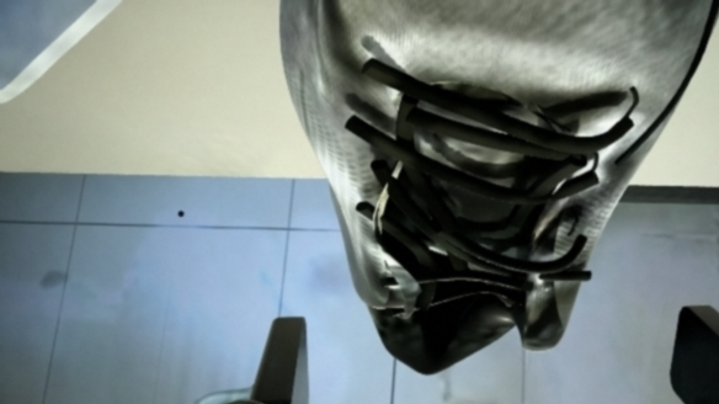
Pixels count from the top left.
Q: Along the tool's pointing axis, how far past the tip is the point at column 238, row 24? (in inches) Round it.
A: 4 inches
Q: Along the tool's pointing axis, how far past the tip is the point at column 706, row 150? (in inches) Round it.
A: 6 inches
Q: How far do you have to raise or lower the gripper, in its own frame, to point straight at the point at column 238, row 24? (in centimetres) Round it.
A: Up 7 centimetres
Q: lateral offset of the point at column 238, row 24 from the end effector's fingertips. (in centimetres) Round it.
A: Left 7 centimetres
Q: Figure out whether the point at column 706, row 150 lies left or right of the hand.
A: Right
